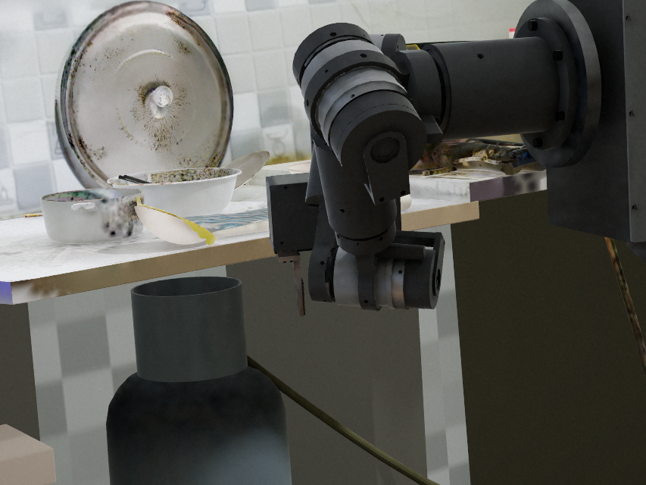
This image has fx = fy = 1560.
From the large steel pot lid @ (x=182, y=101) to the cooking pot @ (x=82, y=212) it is 2.0 ft.
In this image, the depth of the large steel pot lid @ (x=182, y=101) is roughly 9.3 ft.
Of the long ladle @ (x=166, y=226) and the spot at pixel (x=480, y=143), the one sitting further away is the spot at pixel (x=480, y=143).
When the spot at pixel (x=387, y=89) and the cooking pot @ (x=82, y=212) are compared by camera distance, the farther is the cooking pot @ (x=82, y=212).
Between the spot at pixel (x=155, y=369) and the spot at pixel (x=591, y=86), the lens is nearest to the spot at pixel (x=591, y=86).
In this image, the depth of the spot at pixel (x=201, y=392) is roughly 8.2 ft.
